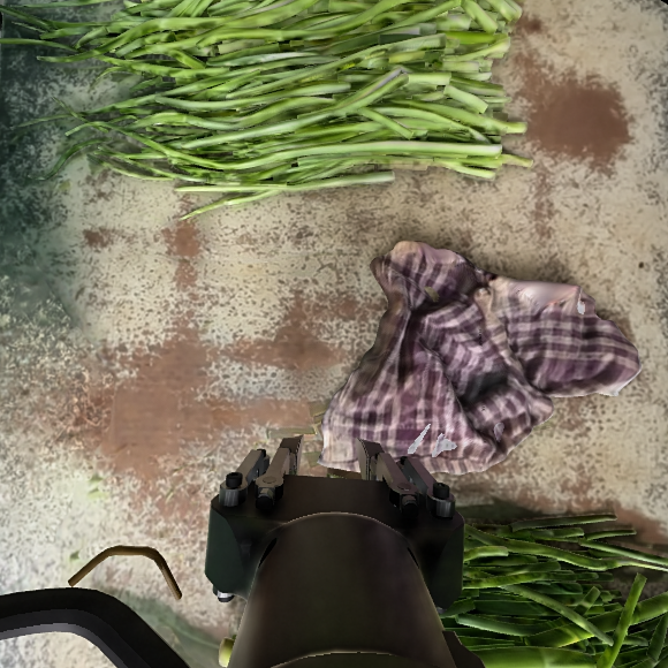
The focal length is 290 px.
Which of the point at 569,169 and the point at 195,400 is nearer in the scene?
the point at 195,400

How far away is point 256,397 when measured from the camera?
0.236 m

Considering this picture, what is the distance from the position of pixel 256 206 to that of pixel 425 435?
0.234 m

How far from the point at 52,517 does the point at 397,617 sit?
30.4 cm

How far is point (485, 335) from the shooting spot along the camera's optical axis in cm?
23.4

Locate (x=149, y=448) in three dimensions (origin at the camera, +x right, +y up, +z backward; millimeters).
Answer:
(-148, -91, -231)

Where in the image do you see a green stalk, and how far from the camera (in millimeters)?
(242,133), 222 millimeters

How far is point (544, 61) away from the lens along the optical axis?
0.847ft

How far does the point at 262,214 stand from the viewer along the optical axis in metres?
0.243

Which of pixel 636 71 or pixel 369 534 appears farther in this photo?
pixel 636 71

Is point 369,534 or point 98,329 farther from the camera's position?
point 98,329

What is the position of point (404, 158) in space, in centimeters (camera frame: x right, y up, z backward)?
(5.7, 14.4, -23.9)

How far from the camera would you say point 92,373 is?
0.231 metres

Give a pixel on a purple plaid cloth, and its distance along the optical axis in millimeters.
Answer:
[465,415], 224 millimeters

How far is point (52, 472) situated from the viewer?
0.745ft

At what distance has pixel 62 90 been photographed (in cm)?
24.1

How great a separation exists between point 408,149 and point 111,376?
0.979 feet

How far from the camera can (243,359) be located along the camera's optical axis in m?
0.237

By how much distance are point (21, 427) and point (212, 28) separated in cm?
35.7
